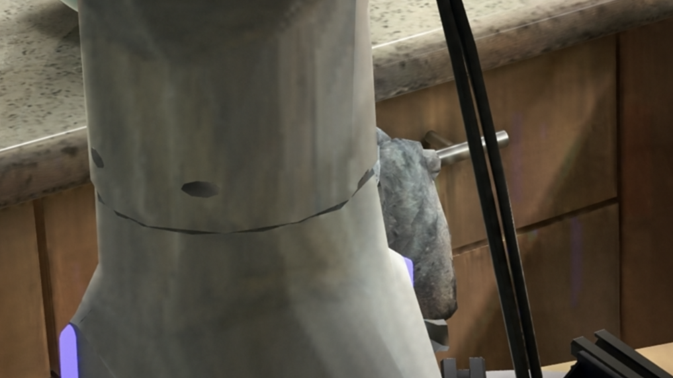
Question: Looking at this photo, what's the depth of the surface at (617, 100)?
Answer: 205 cm

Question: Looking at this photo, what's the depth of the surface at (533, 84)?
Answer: 200 cm

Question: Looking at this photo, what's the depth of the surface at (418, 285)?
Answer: 194 cm

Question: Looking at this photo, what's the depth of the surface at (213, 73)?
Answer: 111 cm

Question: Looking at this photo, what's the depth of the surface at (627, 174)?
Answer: 207 cm

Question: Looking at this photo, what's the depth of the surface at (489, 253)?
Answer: 204 cm

